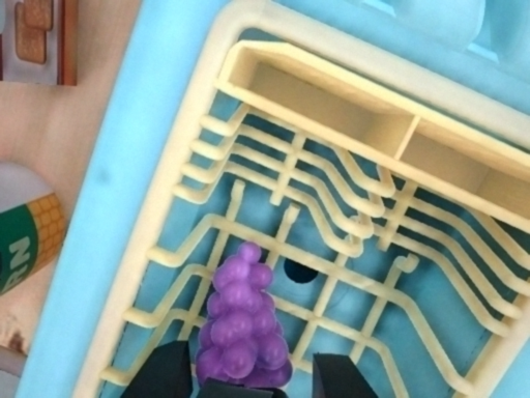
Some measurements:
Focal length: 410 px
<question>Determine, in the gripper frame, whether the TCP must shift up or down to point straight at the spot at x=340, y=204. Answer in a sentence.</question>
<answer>For pointing at the spot at x=340, y=204, the required vertical shift in the gripper frame is up.</answer>
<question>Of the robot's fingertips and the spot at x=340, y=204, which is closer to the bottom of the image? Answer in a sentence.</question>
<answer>The robot's fingertips are closer to the bottom edge than the spot at x=340, y=204.</answer>
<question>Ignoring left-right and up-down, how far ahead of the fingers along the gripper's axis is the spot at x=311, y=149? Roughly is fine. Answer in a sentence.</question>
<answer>Projected onto the approach axis, the distance from the fingertips to the spot at x=311, y=149 comes to 3 cm.</answer>
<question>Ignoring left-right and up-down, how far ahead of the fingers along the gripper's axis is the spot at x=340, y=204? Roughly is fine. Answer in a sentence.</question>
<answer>Projected onto the approach axis, the distance from the fingertips to the spot at x=340, y=204 comes to 3 cm.</answer>
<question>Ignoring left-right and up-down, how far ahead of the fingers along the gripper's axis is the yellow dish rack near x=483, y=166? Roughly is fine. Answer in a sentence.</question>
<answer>Projected onto the approach axis, the distance from the fingertips to the yellow dish rack near x=483, y=166 comes to 1 cm.</answer>
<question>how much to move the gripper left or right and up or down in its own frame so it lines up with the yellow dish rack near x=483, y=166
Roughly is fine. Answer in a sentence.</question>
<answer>The in-plane displacement from the gripper axis to the yellow dish rack near x=483, y=166 amounts to 9 cm to the right and 8 cm up.</answer>
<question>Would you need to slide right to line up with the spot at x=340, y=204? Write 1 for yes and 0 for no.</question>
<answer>1</answer>
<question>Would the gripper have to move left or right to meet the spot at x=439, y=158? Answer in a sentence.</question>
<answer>To bring the tool in line with the spot at x=439, y=158, nudge it right.</answer>
